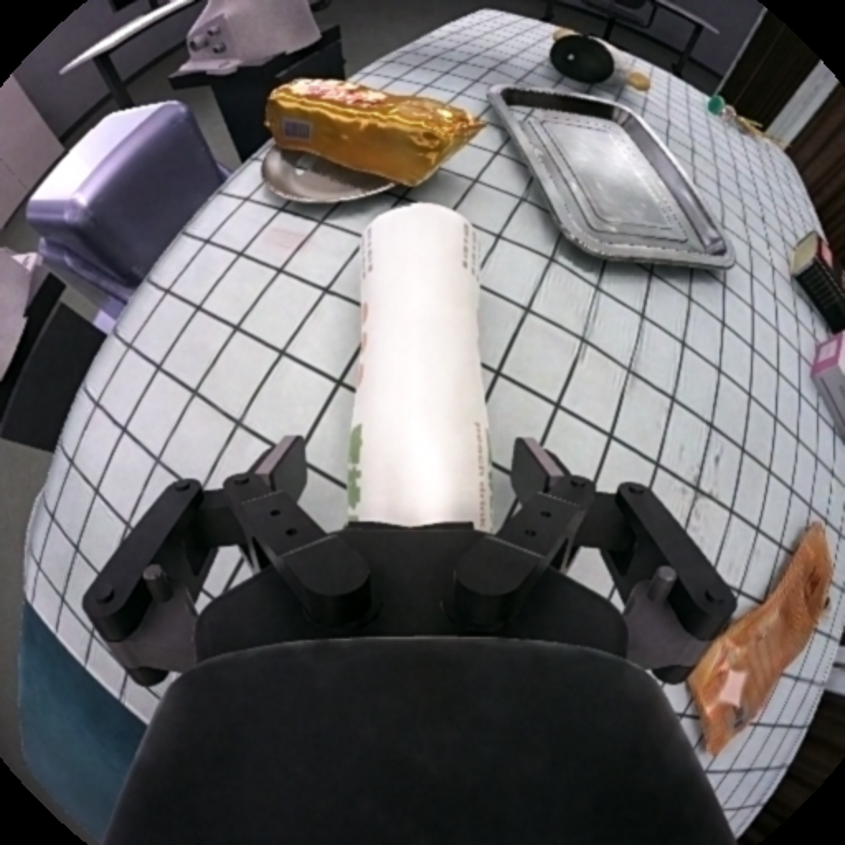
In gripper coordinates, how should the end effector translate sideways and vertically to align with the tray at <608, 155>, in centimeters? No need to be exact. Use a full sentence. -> In the gripper frame, pointing the fingers straight at the tray at <608, 155> calls for a shift of 18cm right and 21cm up.
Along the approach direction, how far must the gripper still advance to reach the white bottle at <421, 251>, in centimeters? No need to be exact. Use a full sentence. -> In the gripper's forward direction, the gap from the tips to the white bottle at <421, 251> measures 2cm.
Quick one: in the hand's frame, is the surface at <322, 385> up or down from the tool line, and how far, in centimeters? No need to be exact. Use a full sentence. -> The TCP, moving up or down in the tool frame to center on the surface at <322, 385>, needs to go 2cm up.
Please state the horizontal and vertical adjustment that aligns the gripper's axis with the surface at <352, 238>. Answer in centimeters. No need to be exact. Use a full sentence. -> The in-plane displacement from the gripper axis to the surface at <352, 238> amounts to 4cm left and 10cm up.
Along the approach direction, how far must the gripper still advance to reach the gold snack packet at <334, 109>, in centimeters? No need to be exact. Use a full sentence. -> In the gripper's forward direction, the gap from the tips to the gold snack packet at <334, 109> measures 10cm.
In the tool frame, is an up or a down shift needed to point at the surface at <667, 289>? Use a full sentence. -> In gripper coordinates, the vertical direction toward the surface at <667, 289> is up.
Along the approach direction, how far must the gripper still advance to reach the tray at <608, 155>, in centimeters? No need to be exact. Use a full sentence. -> In the gripper's forward direction, the gap from the tips to the tray at <608, 155> measures 17cm.
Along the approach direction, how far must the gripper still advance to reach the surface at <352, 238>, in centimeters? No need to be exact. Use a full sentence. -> In the gripper's forward direction, the gap from the tips to the surface at <352, 238> measures 10cm.
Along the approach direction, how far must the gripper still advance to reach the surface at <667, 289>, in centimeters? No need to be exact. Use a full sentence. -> In the gripper's forward direction, the gap from the tips to the surface at <667, 289> measures 9cm.
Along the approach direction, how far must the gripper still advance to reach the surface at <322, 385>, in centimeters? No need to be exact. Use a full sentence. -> In the gripper's forward direction, the gap from the tips to the surface at <322, 385> measures 5cm.
